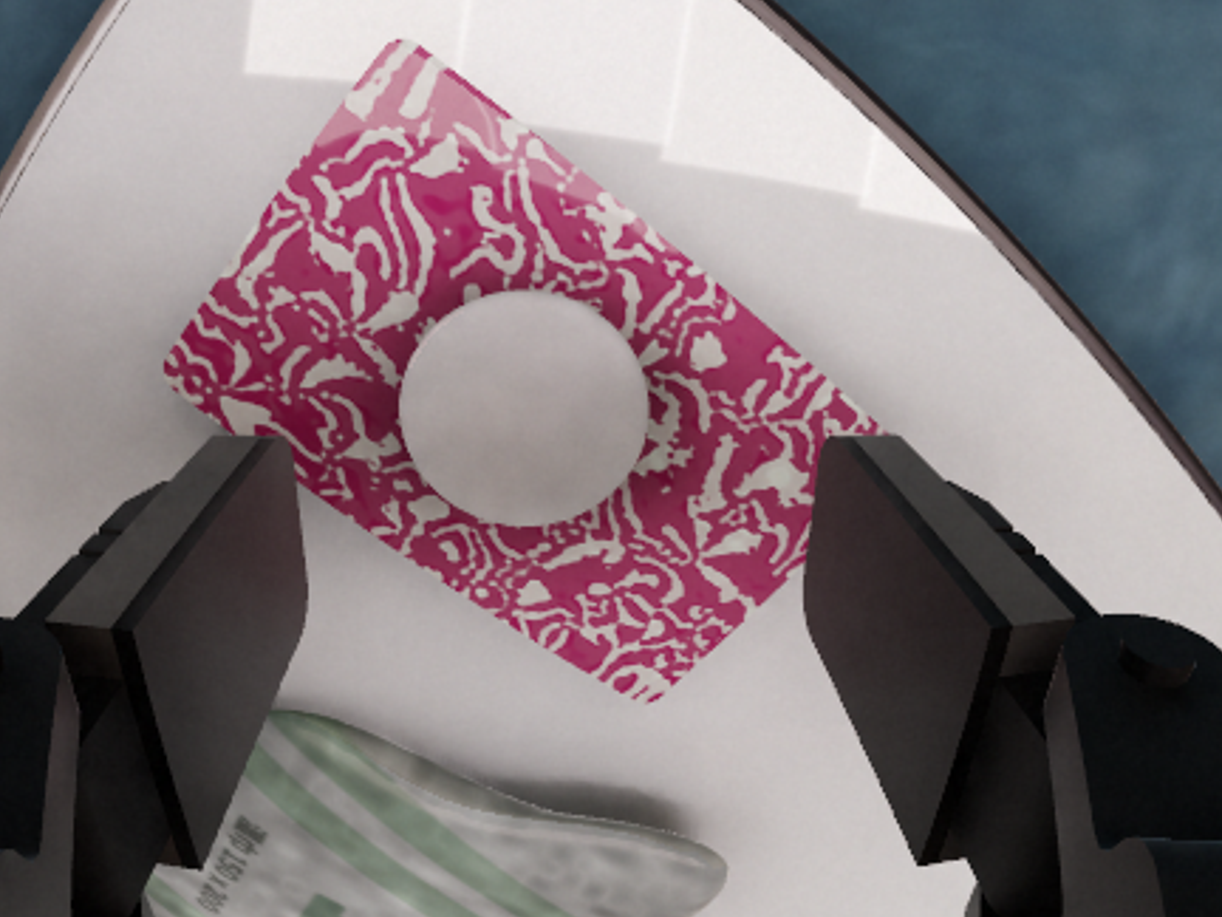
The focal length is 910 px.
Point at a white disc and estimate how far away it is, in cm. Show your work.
Location: (516, 414)
Edge pixels: (399, 408), (647, 408)
Apparent size = 647 − 399 = 248 px
Real size ≈ 2.9 cm
Depth = focal length × real size / apparent size = 910 × 2.9 / 248 = 10.6 cm
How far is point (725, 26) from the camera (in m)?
0.10
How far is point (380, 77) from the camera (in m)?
0.10
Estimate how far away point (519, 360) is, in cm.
10.1
